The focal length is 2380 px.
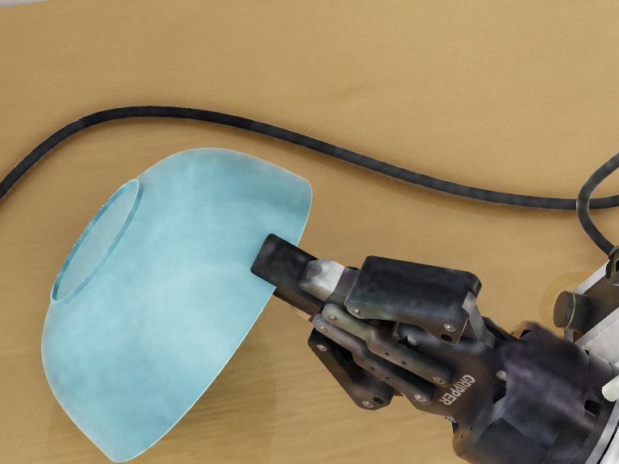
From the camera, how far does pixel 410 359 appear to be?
1102 mm

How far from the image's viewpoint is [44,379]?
1250 mm

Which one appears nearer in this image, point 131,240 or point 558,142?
point 131,240

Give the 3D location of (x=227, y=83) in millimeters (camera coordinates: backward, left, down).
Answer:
(-1348, 46, -84)

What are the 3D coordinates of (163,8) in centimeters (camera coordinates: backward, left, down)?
(-136.9, 8.4, -12.9)

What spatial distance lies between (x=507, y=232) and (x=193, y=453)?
0.720 ft

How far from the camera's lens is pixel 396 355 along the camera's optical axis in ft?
3.620

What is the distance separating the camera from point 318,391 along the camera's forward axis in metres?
1.259

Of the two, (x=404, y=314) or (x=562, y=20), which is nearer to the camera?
(x=404, y=314)

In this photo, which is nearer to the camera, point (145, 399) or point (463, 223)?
point (145, 399)

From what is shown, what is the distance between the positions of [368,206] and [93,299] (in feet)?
0.785

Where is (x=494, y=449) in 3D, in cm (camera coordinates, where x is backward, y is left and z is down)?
(-110.2, -8.6, 10.1)

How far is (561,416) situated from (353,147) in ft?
0.946

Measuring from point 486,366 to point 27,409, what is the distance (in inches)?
10.82

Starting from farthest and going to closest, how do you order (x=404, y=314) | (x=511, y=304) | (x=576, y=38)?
(x=576, y=38) → (x=511, y=304) → (x=404, y=314)

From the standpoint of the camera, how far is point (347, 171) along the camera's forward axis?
1326 mm

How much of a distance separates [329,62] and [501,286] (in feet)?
0.554

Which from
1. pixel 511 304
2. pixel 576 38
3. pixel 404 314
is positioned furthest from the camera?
pixel 576 38

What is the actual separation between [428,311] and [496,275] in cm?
23.8

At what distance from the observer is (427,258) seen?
130.3cm

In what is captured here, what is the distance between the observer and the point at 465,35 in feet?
4.515

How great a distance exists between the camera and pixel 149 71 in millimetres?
1347

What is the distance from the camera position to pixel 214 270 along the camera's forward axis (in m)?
1.105
